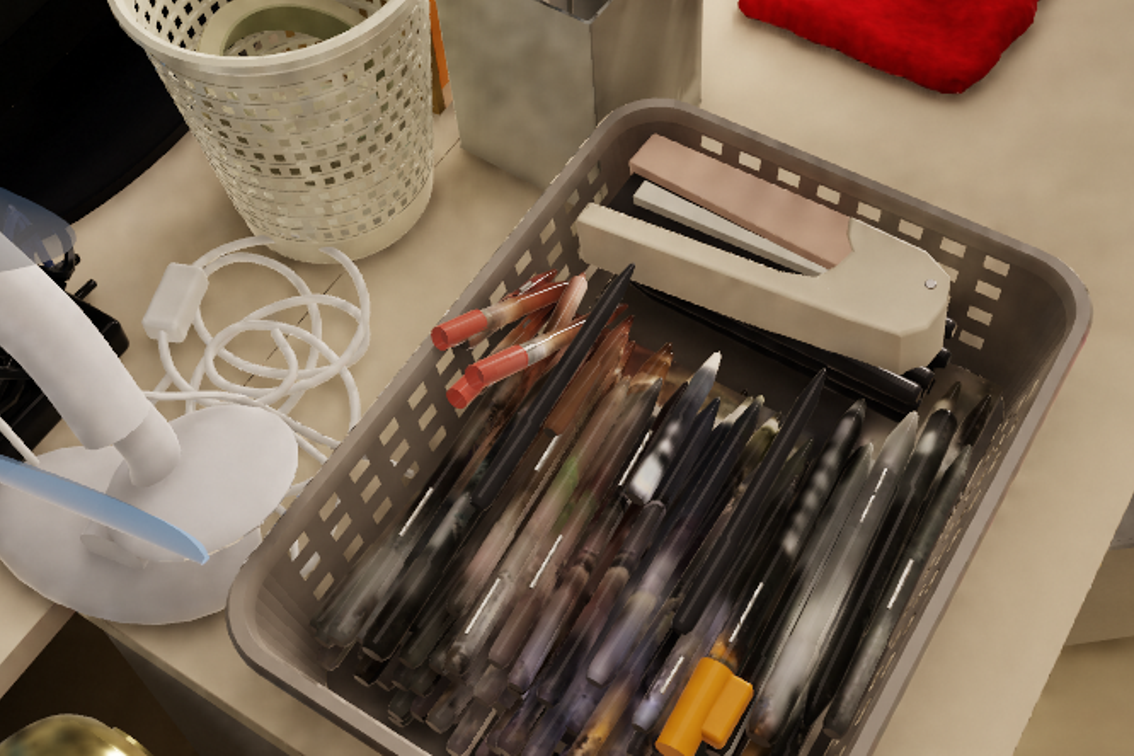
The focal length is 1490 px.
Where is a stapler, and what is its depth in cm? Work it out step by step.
Position in the image: (692, 218)
Opposite edges: (614, 196), (944, 320)
Apparent span = sqrt((944 - 614)**2 + (320 - 196)**2) = 353 px
Real span ~ 14.8 cm
Depth = focal length * real span / apparent span = 1490 * 14.8 / 353 = 62.5 cm
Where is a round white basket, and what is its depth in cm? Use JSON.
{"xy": [358, 218], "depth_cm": 67.6}
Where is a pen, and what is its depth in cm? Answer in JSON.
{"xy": [843, 652], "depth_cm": 52.4}
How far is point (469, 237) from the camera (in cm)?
71.0
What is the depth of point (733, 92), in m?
0.755
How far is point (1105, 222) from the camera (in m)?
0.692
